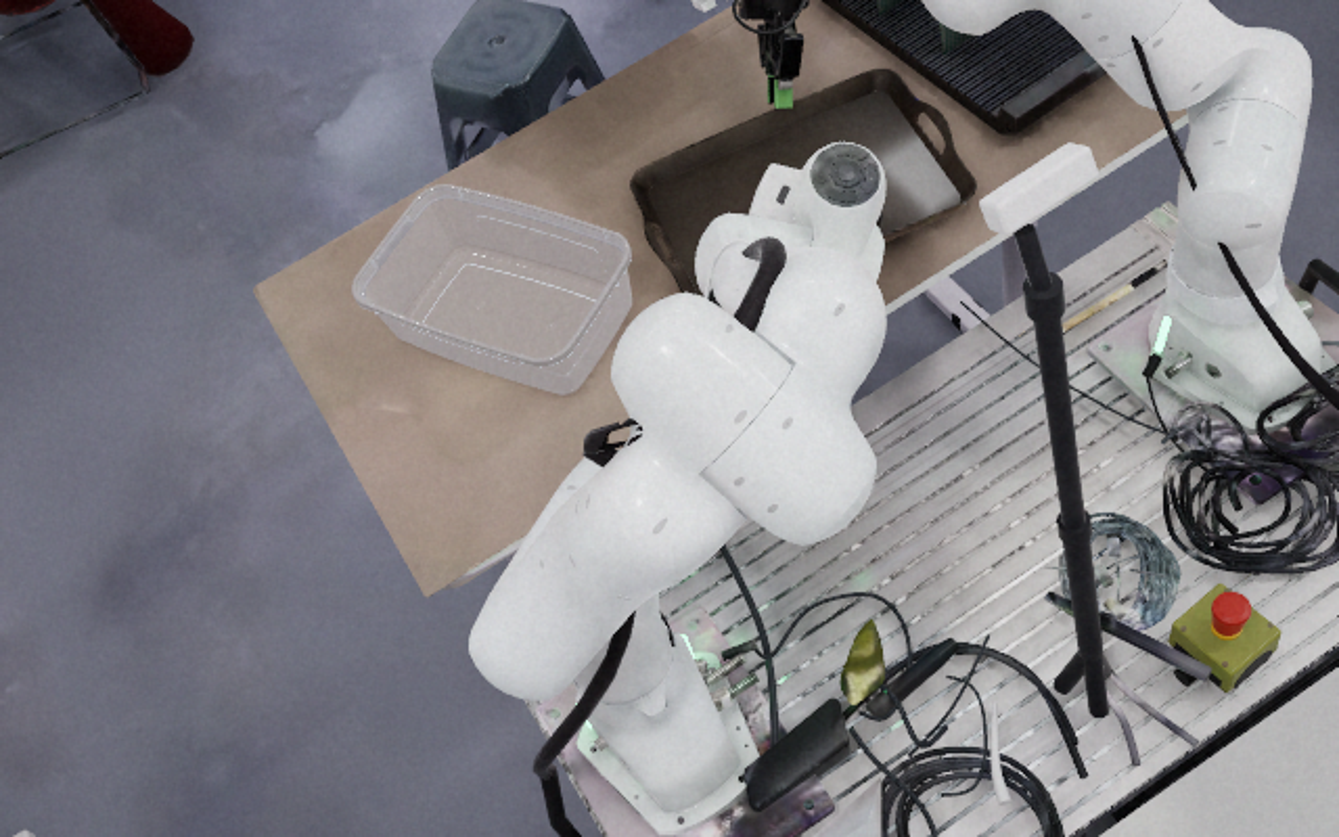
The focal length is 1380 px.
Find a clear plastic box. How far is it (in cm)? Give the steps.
Location: (507, 308)
Opposite edges: (378, 244), (620, 325)
Size in pixels = √((620 − 378)² + (325 − 244)²) = 255 px
True size ≈ 33.5 cm
Distance = focal length × true size / size in pixels = 1380 × 33.5 / 255 = 181.3 cm
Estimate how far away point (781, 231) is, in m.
1.378
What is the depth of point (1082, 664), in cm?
142.5
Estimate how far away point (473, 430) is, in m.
1.707
